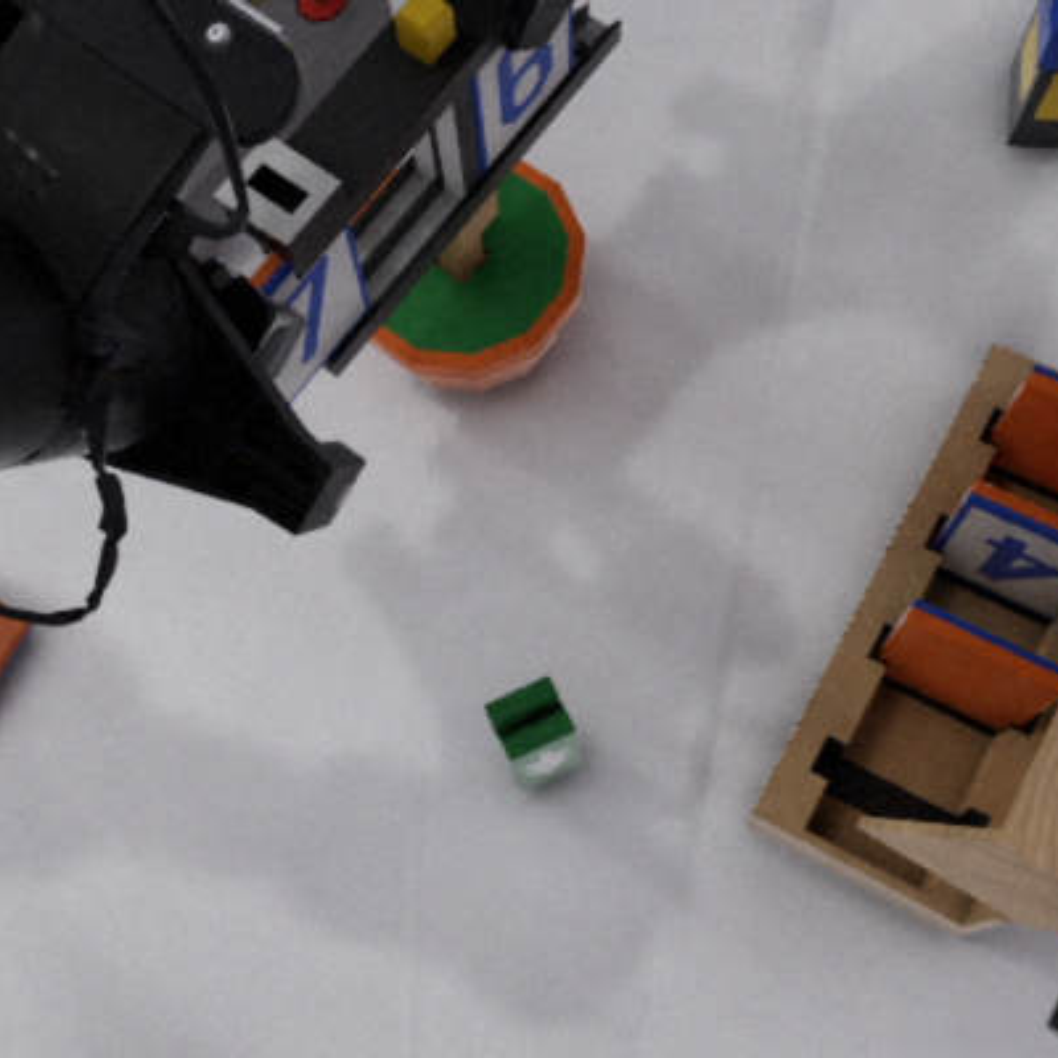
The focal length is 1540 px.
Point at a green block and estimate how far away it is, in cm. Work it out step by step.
Location: (546, 728)
Opposite edges: (502, 748), (569, 717)
Span in pixels = √((569 - 502)² + (748 - 717)²) = 74 px
Actual span ≈ 2.4 cm
Distance = focal length × actual span / span in pixels = 1540 × 2.4 / 74 = 49.9 cm
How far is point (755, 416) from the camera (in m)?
0.586
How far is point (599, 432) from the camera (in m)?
0.595
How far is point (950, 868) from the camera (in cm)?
42.1
